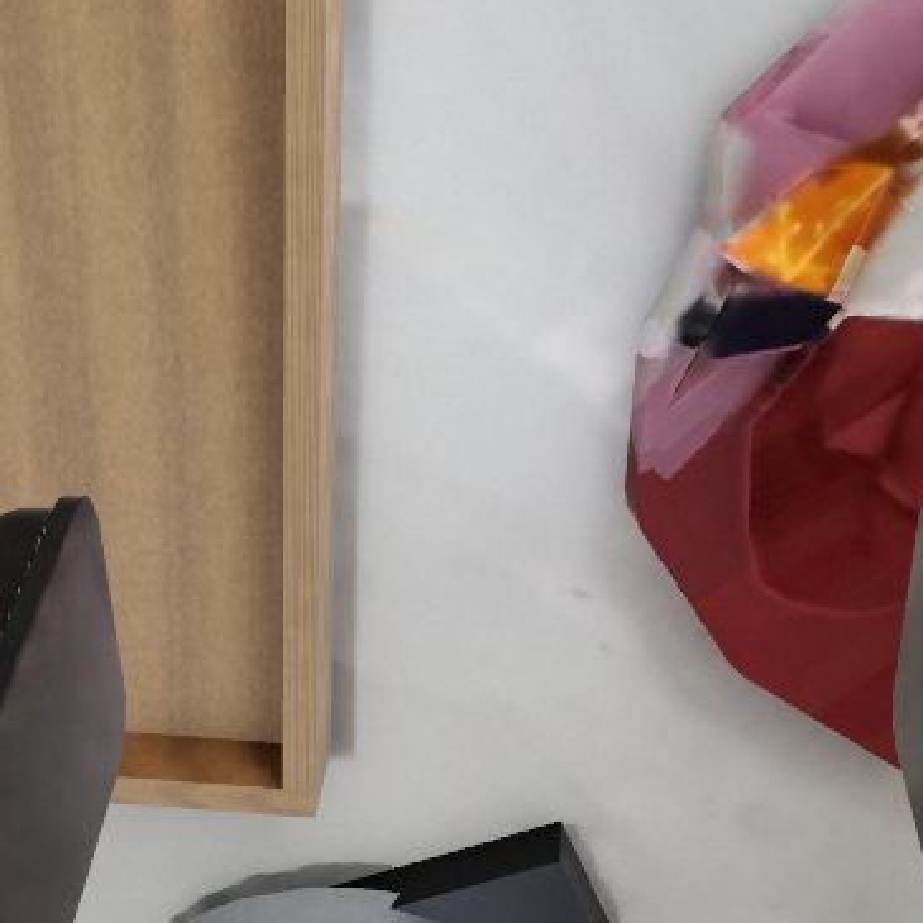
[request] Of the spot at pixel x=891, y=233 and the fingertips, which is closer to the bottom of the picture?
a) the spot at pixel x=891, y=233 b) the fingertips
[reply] b)
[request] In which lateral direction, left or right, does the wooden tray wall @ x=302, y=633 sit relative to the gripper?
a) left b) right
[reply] a)
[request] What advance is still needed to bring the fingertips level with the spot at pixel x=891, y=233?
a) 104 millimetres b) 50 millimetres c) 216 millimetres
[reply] c)
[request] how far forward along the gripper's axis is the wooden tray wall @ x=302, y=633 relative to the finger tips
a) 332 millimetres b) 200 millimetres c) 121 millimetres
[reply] b)
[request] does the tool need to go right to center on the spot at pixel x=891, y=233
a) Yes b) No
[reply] a)
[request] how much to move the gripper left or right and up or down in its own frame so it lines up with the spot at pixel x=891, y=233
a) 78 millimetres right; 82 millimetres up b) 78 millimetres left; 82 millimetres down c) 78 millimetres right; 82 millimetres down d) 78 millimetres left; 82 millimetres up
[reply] c)
